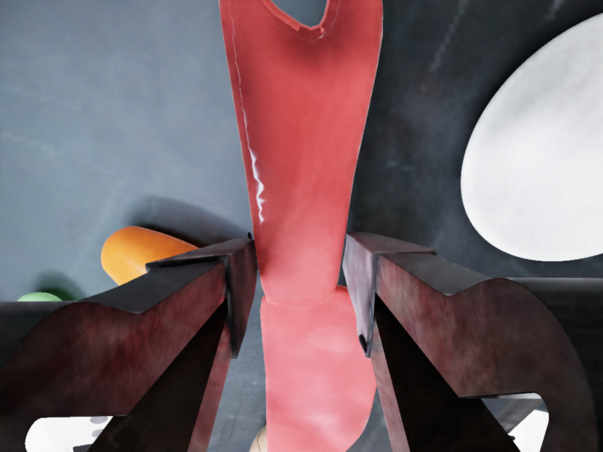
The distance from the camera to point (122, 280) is 5.9 inches.
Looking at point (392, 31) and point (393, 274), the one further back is point (392, 31).
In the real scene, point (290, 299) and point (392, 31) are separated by 3.8 inches, point to point.
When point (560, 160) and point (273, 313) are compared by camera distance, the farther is point (560, 160).
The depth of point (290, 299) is 4.1 inches.
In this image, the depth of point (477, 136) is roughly 5.4 inches.
